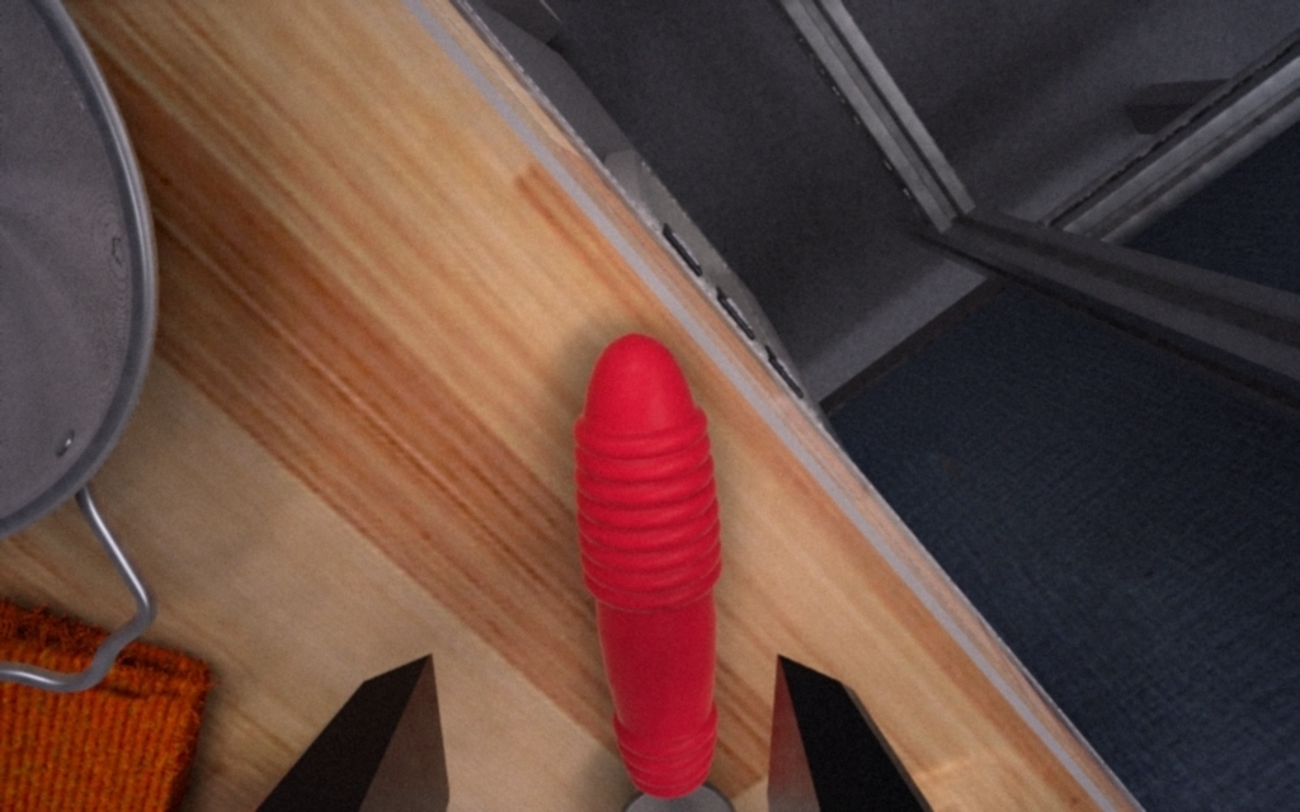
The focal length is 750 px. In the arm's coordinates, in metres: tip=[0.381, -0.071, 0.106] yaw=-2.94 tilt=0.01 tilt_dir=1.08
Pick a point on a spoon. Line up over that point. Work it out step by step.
Spoon: pixel (655, 470)
Where the gripper would land: (613, 626)
Gap right in the picture ~ 0.007 m
Gap up in the picture ~ 0.028 m
Picture right, in the arm's axes = (cos(yaw), sin(yaw)) = (cos(-2.94), sin(-2.94)) = (-0.980, -0.200)
Picture up, in the arm's axes = (-sin(yaw), cos(yaw)) = (0.200, -0.980)
Move = gap right * picture right + gap up * picture up = 0.007 * (-0.980, -0.200) + 0.028 * (0.200, -0.980) = (-0.001, -0.029) m
Goal = tip + move = (0.381, -0.071) + (-0.001, -0.029) = (0.380, -0.100) m
Length of the move = sqrt((-0.001)**2 + (-0.029)**2) = 0.029 m
Already lined up (within 0.02 m)? 0.029 >= 0.02, so no
